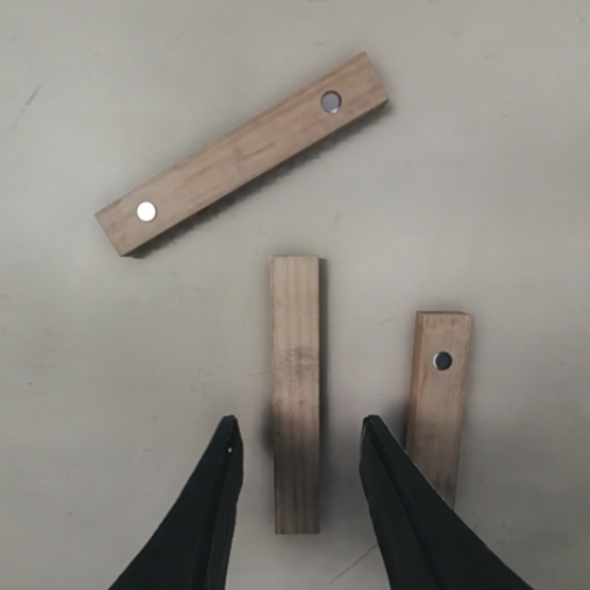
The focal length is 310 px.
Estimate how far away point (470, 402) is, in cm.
12.3
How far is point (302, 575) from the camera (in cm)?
13.2
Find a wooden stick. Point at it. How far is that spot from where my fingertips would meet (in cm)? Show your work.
Where the fingertips would meet: pixel (301, 433), depth: about 10.8 cm
Wooden stick: pixel (332, 94), depth: about 10.6 cm
Ahead = object depth - fingertip depth = 10.6 - 10.8 = -0.2 cm
Right of the fingertips: about 1.0 cm
Down from the fingertips: about -11.6 cm
Total distance = sqrt(ahead^2 + right^2 + down^2) = sqrt((-0.2)^2 + 1.0^2 + (-11.6)^2) = 11.6 cm
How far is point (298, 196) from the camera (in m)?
0.12
